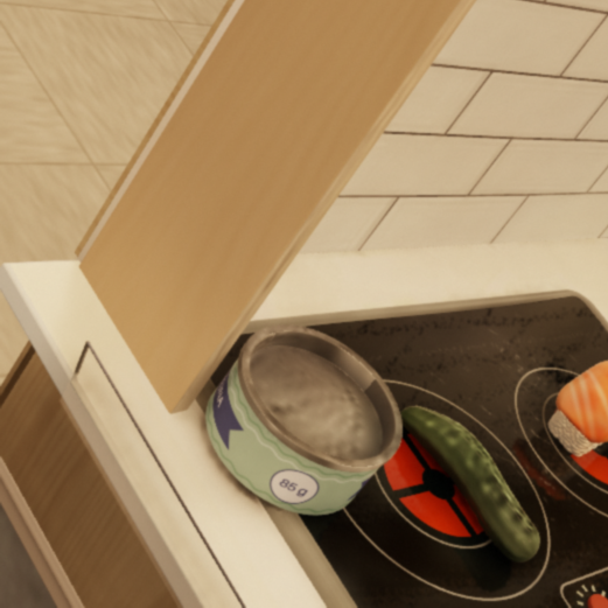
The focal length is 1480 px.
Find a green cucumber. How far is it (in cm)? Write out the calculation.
Position in the image: (440, 446)
Opposite edges: (420, 406), (534, 555)
Size in the image = √((534 - 420)² + (555 - 406)²) = 188 px
Physical size ≈ 7.5 cm
Depth = focal length · physical size / size in the image = 1480 · 7.5 / 188 = 59.0 cm
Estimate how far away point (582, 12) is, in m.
0.63
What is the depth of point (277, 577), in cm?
50.2
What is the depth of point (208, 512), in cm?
50.6
